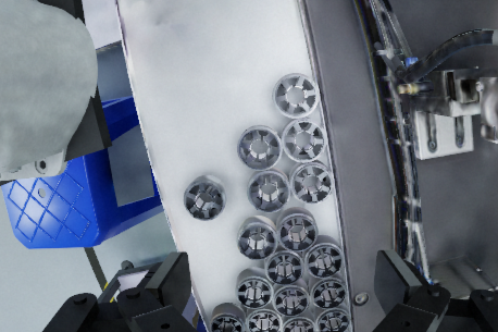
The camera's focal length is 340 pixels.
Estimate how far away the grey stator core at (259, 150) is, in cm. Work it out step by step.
Actual span ≈ 3.7 cm
Endpoints: (259, 124), (259, 170)
Apparent span = 170 - 124 = 46 px
Distance from the camera = focal length * actual span / apparent span = 340 * 3.7 / 46 = 27.3 cm
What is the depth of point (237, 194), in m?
0.294
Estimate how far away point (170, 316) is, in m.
0.084
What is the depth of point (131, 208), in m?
0.823
